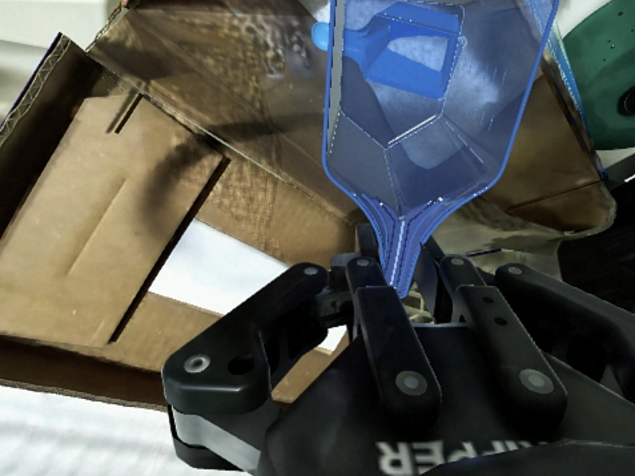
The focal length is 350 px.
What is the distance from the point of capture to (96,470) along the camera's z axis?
1.688 feet

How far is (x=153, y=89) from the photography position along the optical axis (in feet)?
0.594

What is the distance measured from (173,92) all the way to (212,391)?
0.167m

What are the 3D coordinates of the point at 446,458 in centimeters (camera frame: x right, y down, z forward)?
(2.3, 3.8, 6.2)

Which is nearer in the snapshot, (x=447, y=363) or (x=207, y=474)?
(x=447, y=363)

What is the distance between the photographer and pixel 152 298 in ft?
0.733

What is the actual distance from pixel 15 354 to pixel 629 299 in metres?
2.029

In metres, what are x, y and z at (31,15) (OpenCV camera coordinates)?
(-0.285, -0.225, 0.364)

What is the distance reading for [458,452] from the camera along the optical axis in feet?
0.204

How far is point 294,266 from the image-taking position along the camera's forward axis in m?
0.121

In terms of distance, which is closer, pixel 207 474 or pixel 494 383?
pixel 494 383

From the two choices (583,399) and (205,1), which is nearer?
(583,399)

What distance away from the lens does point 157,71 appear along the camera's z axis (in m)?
0.188

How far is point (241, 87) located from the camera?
23.3cm

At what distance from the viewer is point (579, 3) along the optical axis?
0.331 meters

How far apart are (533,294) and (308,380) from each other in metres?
0.228

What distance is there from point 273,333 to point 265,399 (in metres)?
0.021
